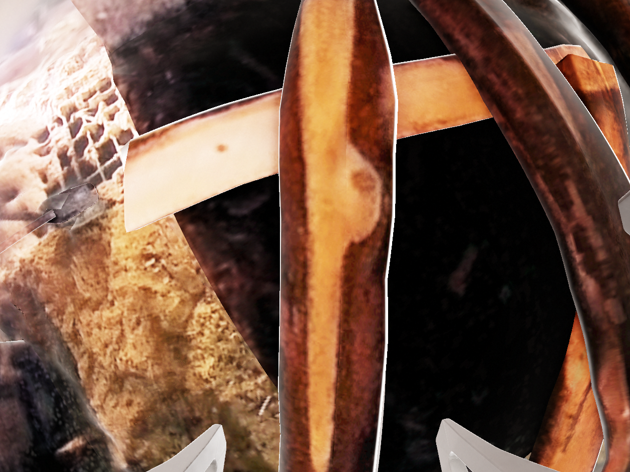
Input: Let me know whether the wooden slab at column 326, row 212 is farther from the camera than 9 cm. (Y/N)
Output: Y.
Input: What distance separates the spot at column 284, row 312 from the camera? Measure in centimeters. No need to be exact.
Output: Around 18 cm.
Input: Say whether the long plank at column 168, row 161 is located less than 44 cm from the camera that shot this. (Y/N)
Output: Y.
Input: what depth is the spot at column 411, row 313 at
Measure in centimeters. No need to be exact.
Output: Around 20 cm.
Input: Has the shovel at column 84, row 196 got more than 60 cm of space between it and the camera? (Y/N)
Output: Y.
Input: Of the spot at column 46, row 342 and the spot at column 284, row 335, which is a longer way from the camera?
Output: The spot at column 46, row 342.
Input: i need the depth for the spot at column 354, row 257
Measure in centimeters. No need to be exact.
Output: Around 17 cm.
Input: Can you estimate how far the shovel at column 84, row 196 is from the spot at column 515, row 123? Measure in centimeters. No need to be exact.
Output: Around 133 cm.
